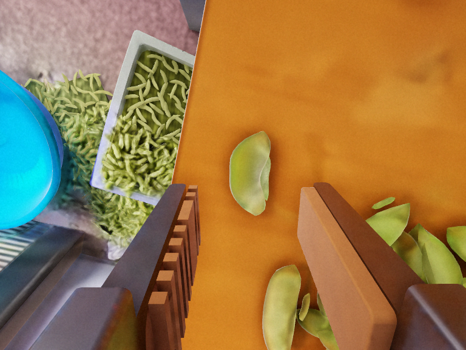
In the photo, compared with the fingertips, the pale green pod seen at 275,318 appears lower.
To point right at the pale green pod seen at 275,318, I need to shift 1 cm right and 5 cm down.
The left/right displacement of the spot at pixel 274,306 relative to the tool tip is 1 cm right.
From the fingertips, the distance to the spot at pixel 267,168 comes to 2 cm.
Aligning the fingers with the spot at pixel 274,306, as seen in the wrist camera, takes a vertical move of 5 cm down.
